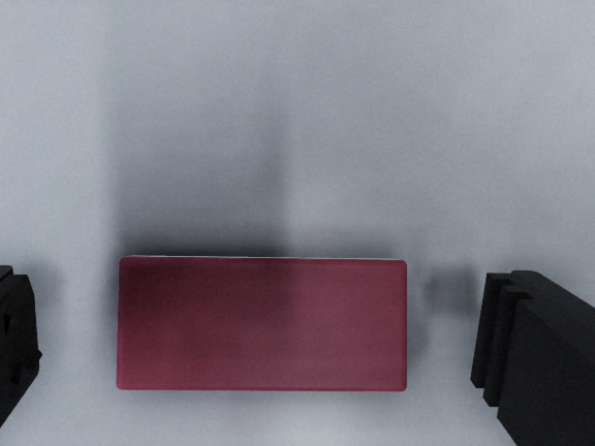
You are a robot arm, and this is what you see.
**Hey, is the hand aimed at the spot at pixel (575,136) to within about 1 in?
Options: Yes | No**
No

**how much up/down does the arm need to go, in the gripper's own frame, to face the spot at pixel (66,439) straight on
Options: up by 1 in | down by 1 in**
down by 1 in

**Are my fingertips within 0.8 in of the spot at pixel (494,153)?
Options: No | Yes**
No

**How far forward along the gripper's pointing direction does the spot at pixel (575,136) sit relative to the gripper's fingertips? [inches] Roughly is fine.**
1 in

**Which direction, left or right, aligns the end effector with the dark pink domino?
Options: left | right**
left

**The spot at pixel (66,439): left or right of the hand?
Options: right | left**
left

